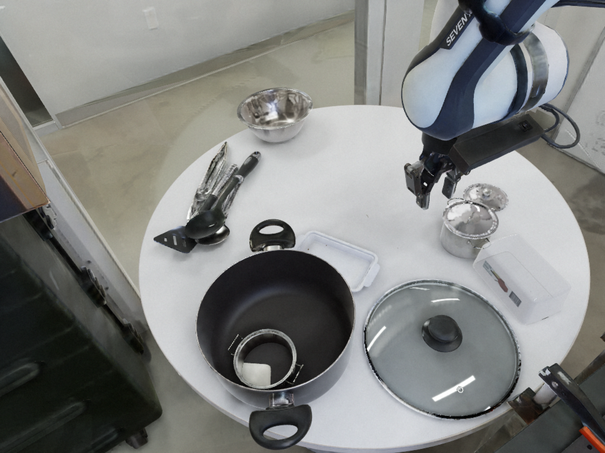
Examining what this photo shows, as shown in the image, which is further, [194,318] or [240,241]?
[240,241]

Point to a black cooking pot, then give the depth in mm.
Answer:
(318, 302), 760 mm

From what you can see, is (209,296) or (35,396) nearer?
(209,296)

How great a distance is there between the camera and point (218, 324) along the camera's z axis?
728 mm

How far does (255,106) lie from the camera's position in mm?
1155

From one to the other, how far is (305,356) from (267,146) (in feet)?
1.984

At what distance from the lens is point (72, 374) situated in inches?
38.88

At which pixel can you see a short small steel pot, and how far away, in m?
[257, 374], 0.681 m

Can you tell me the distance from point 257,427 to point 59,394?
0.723 m

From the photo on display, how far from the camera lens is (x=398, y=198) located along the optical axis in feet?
3.066

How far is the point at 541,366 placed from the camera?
65.6cm

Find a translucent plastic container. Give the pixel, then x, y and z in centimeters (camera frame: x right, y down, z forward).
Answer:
[537, 279], at (38.7, 8.8, 68.8)

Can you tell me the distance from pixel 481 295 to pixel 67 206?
1.038m

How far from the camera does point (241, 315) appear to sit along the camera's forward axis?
75.8 cm

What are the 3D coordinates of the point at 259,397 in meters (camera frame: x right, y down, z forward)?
(-0.059, 0.237, 0.578)

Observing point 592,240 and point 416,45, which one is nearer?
point 416,45

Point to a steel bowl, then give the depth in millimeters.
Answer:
(282, 119), 1181 millimeters

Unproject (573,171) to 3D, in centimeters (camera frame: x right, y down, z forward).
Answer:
(128.1, -26.1, 197.0)

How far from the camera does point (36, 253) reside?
87.2 cm

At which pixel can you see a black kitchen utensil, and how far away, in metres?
(212, 215), 0.928 metres

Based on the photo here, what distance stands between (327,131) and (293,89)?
0.150 m

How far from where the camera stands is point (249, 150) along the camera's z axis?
1104mm
